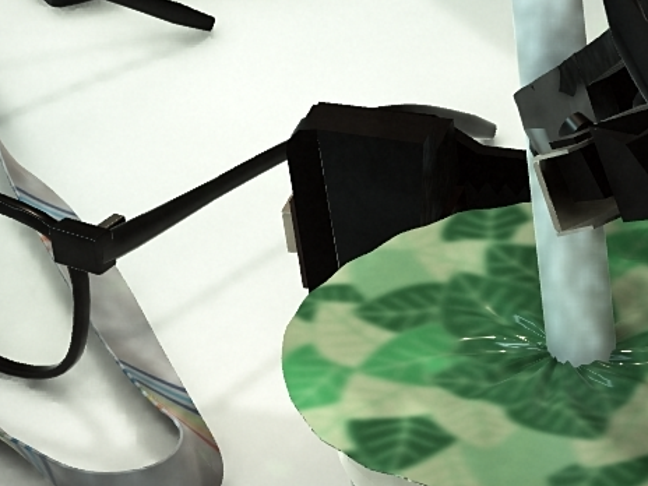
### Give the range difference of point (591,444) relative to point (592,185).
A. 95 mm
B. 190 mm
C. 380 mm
A

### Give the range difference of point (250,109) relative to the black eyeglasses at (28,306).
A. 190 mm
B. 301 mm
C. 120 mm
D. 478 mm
C

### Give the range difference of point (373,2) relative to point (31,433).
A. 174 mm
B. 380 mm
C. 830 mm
A

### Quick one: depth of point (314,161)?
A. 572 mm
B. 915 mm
A

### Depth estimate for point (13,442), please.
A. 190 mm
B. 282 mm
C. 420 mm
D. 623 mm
D

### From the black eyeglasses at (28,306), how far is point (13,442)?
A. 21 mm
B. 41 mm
B

